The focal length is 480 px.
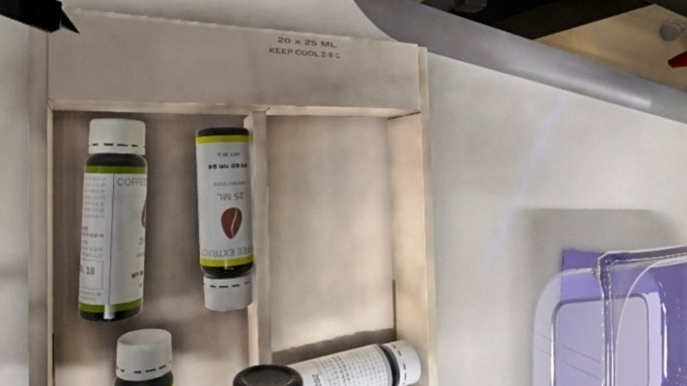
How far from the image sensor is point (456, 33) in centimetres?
30.2

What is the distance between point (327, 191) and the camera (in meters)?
0.253

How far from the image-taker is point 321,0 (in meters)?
0.249

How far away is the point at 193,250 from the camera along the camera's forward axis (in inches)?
8.62

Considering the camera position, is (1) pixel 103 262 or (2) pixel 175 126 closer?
(1) pixel 103 262

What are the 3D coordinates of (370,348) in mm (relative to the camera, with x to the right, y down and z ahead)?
(12, 77, 253)

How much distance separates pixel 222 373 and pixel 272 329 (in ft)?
0.097

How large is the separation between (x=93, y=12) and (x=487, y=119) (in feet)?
0.764

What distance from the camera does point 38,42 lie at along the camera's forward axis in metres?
0.162

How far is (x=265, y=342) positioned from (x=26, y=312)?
97 millimetres

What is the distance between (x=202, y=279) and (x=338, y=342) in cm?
8.1

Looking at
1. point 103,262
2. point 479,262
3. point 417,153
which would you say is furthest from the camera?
point 479,262

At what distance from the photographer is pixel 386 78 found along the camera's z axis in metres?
0.238

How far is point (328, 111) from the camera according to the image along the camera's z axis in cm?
23.8

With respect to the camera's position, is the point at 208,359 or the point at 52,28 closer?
the point at 52,28

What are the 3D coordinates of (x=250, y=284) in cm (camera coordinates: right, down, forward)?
(-4.1, 3.9, 21.3)

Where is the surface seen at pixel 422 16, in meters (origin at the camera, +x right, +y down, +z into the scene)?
(0.048, -0.109, 0.291)

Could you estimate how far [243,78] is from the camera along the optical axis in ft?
0.658

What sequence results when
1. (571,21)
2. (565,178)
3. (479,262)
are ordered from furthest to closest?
(571,21) > (565,178) > (479,262)

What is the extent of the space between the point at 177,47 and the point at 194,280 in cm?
10.5

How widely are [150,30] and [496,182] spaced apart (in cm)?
22.6

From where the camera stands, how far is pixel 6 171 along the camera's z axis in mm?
182

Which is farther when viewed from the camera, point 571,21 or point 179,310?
point 571,21
